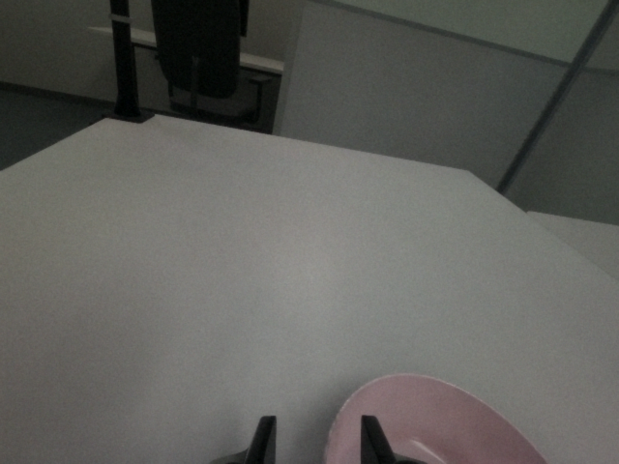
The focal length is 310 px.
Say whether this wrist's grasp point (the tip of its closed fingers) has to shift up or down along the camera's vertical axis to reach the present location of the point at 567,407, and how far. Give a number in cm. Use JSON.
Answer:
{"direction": "down", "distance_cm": 4.6}

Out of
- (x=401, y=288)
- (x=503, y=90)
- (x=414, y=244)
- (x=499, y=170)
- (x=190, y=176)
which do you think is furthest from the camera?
(x=499, y=170)

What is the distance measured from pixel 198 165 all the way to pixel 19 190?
0.209 m

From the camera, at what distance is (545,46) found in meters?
1.076

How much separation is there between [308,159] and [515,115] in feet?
3.409

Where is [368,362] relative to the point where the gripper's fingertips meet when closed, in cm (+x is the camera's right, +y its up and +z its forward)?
(4.1, -1.1, 10.3)

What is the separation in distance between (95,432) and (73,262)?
0.497 ft

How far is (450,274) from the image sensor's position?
1.195 ft

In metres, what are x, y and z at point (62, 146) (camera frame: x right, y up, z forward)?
(-0.347, 0.120, 0.437)

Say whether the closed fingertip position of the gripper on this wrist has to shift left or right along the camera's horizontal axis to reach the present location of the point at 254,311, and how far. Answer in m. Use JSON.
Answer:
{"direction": "left", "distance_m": 0.049}

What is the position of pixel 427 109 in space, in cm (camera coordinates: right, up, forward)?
(44.1, 45.9, 116.9)

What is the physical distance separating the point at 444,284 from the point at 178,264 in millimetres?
277

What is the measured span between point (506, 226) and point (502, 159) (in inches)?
37.30

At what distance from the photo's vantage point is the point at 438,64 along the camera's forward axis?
3.570 ft

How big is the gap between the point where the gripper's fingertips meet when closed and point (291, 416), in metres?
0.066

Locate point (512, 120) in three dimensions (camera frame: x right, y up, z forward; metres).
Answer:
(0.786, 0.433, 1.207)

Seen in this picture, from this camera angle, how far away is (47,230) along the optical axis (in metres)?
0.287

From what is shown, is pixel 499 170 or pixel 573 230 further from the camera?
pixel 499 170

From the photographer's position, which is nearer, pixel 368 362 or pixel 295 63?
pixel 368 362

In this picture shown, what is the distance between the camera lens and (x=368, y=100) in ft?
3.739

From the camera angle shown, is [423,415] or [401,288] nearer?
[423,415]

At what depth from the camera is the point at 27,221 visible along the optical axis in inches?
11.46

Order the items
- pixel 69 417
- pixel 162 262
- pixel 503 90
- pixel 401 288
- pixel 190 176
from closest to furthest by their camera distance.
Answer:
pixel 69 417, pixel 162 262, pixel 401 288, pixel 190 176, pixel 503 90

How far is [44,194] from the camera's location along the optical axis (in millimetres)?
333

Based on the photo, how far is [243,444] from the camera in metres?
0.174

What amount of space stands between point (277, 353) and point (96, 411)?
0.360 feet

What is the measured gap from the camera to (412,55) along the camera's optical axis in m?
1.070
